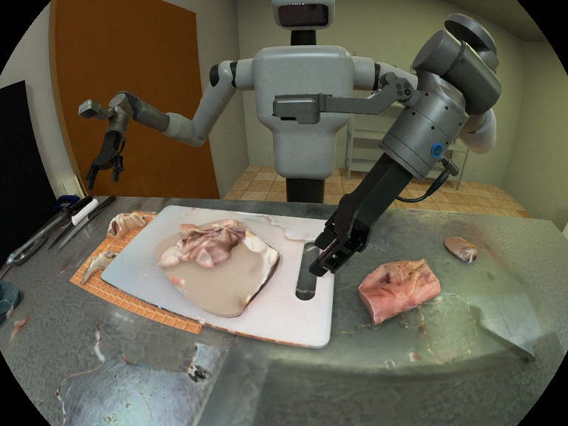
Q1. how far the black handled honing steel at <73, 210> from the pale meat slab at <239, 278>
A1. 786 millimetres

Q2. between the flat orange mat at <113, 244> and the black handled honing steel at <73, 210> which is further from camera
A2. the black handled honing steel

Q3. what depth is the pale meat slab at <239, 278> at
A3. 316 millimetres

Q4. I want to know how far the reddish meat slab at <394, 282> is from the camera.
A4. 307 millimetres

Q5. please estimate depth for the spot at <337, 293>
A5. 322 millimetres

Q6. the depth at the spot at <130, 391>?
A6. 170 millimetres

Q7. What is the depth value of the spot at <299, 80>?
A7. 458 millimetres

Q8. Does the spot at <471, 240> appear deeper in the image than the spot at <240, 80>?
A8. no

